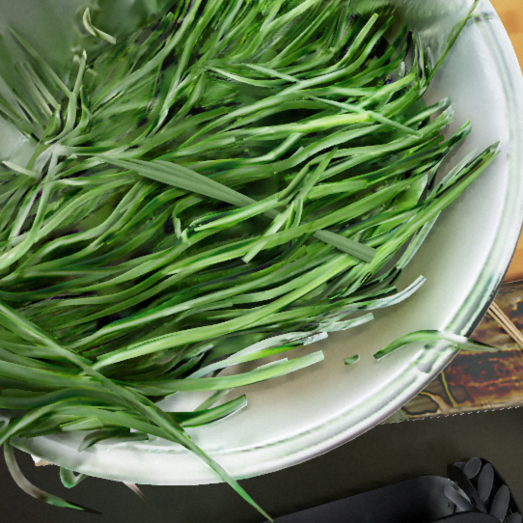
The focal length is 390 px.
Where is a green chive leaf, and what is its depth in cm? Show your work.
Location: (286, 213)
Opposite edges: (266, 235), (338, 148)
Apparent span = √((338 - 266)² + (235 - 148)²) = 113 px
Actual span ≈ 7.1 cm
Distance from the camera = focal length × actual span / apparent span = 390 × 7.1 / 113 = 24.5 cm
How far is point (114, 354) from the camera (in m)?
0.197
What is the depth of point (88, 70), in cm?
33.5
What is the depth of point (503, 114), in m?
0.211
